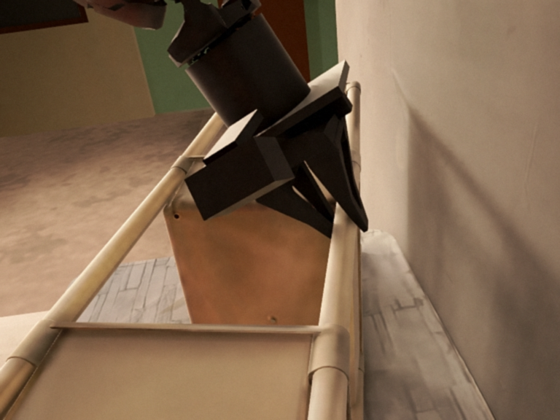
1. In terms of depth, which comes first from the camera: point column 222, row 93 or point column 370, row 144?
Point column 222, row 93
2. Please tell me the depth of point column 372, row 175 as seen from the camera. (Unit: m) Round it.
Approx. 0.85 metres
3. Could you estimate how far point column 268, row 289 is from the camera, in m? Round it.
Approx. 0.41 metres
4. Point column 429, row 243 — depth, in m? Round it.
Approx. 0.59 metres
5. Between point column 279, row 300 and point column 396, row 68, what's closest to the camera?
Point column 279, row 300
